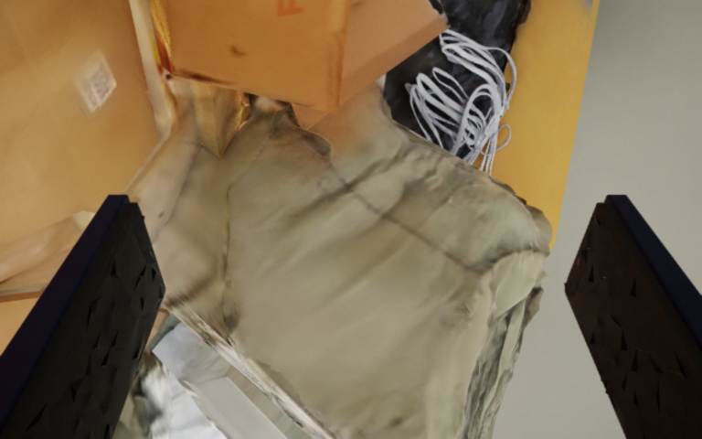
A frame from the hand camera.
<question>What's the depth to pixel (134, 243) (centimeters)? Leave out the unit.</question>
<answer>9.8</answer>
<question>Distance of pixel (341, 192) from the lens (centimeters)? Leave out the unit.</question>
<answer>75.0</answer>
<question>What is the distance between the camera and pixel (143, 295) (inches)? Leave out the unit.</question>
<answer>4.0</answer>
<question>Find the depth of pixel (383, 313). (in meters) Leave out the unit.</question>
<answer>0.714</answer>
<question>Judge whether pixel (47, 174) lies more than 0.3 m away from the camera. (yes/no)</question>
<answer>yes</answer>
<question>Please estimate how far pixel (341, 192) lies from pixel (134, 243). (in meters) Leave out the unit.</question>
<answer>0.653</answer>
